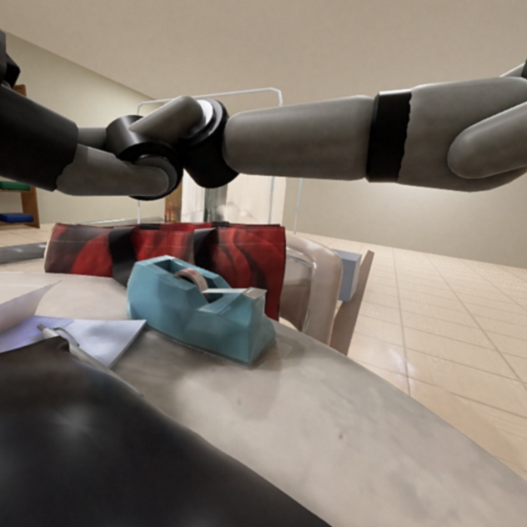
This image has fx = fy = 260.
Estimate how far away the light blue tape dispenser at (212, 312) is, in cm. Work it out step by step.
Actual span ≈ 16.7 cm
Edges: (127, 282), (275, 335)
Span in the image = √((275 − 127)² + (335 − 282)²) = 157 px
Distance = focal length × actual span ÷ span in the image = 260 × 16.7 ÷ 157 = 27.7 cm
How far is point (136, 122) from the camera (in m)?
0.212
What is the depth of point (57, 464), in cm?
8.5
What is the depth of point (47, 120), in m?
0.173
